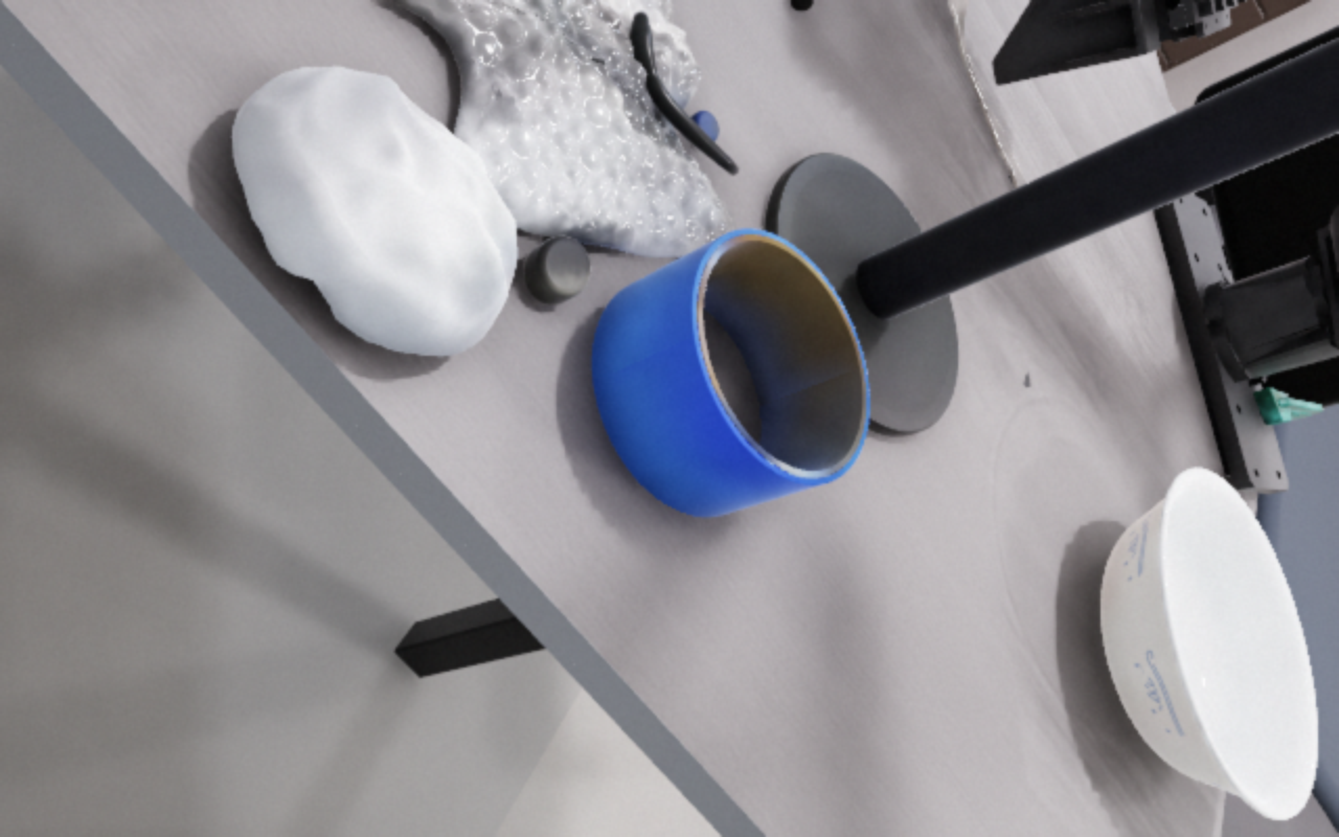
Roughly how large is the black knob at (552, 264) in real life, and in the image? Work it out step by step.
True size ≈ 1.7 cm
Edge pixels: (541, 244), (572, 297)
Size in pixels = √((572 − 541)² + (297 − 244)²) = 61 px
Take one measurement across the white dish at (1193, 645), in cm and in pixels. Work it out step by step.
True size ≈ 12.8 cm
Edge pixels: (1163, 500), (1250, 805)
Size in pixels = √((1250 − 1163)² + (805 − 500)²) = 317 px
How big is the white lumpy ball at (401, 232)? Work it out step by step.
True size ≈ 7.6 cm
Edge pixels: (254, 94), (495, 319)
Size in pixels = √((495 − 254)² + (319 − 94)²) = 330 px
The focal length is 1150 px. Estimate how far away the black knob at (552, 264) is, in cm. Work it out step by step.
Distance = focal length × true size ÷ size in pixels = 1150 × 1.7 ÷ 61 = 32.0 cm
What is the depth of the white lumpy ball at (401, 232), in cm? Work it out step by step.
Distance = focal length × true size ÷ size in pixels = 1150 × 7.6 ÷ 330 = 26.5 cm
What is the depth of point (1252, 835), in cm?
150.6
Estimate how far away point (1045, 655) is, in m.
0.485
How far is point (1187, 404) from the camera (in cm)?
68.4
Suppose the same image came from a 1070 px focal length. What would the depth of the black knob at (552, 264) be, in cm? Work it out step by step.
Distance = focal length × true size ÷ size in pixels = 1070 × 1.7 ÷ 61 = 29.8 cm
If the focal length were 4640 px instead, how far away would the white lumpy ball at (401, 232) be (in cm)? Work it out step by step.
Distance = focal length × true size ÷ size in pixels = 4640 × 7.6 ÷ 330 = 106.9 cm
